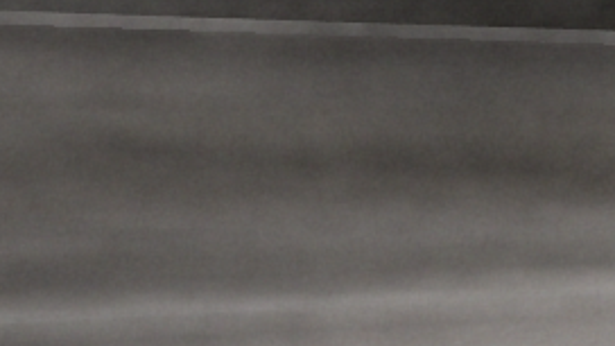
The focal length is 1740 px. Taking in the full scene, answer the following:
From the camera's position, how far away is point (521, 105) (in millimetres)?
127

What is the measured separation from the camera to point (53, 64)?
108mm

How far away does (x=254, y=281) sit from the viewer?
0.398 ft

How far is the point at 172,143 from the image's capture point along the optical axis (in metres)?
0.113

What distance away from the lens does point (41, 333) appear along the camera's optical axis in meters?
0.121

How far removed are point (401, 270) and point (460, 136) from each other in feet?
0.035

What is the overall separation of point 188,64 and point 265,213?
12 millimetres

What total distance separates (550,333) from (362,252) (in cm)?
2.9

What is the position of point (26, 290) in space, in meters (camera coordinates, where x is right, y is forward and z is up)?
(-0.018, 0.113, -0.008)

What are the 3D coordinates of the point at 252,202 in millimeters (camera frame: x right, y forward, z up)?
(-4, 116, -2)

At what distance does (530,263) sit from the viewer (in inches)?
5.22

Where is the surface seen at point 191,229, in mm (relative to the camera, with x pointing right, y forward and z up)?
(-8, 115, -4)

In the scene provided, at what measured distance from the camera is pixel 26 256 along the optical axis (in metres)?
0.111

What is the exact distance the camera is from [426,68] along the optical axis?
122 millimetres

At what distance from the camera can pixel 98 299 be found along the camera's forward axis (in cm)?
11.6
